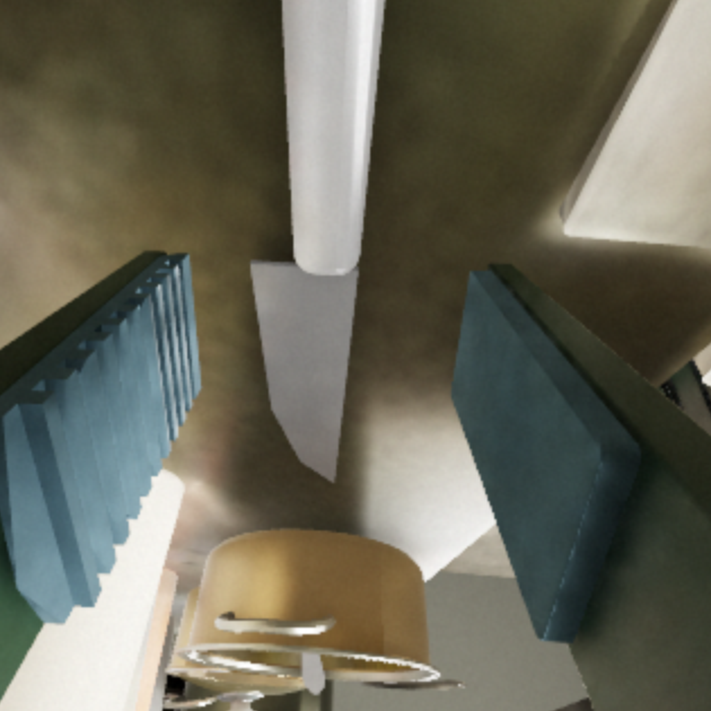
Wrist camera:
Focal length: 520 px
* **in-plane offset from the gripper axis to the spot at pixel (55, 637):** Left 5.0 in, then down 7.6 in.
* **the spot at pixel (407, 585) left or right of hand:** Right.
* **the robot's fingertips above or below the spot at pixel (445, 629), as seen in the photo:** Above.
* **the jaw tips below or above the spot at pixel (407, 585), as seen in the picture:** Above.
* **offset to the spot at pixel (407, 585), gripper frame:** Right 2.3 in, then down 11.9 in, then forward 7.9 in.
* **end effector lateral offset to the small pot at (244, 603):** Left 2.4 in.
